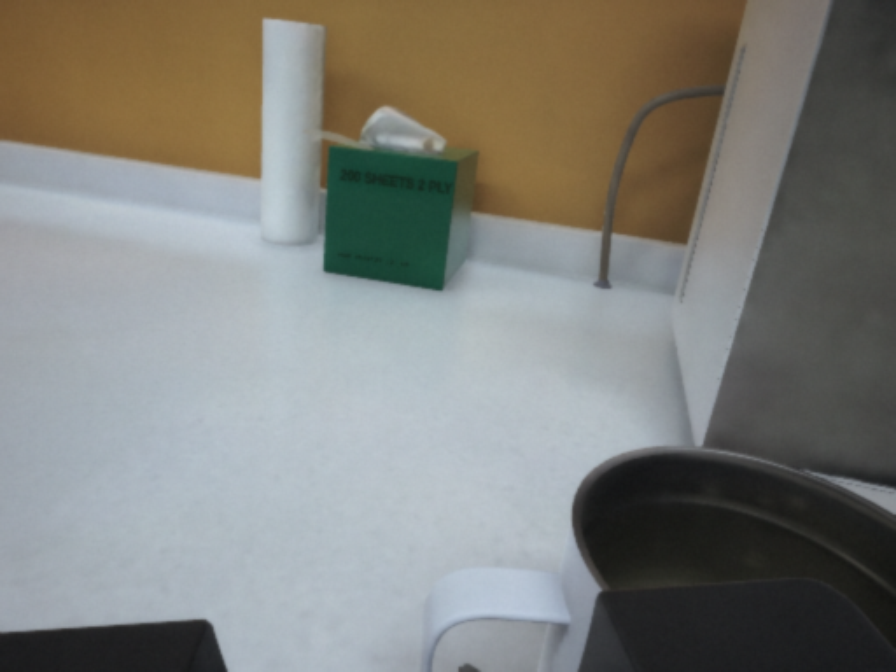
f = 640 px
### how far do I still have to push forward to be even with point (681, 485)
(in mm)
about 32 millimetres

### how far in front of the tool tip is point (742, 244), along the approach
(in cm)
about 18.9 centimetres

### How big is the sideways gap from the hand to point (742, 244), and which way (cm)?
right 16.9 centimetres

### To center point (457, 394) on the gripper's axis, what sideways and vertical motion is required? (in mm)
right 34 millimetres and down 55 millimetres

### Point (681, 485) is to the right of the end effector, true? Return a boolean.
true

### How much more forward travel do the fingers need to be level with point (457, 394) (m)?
about 0.243 metres

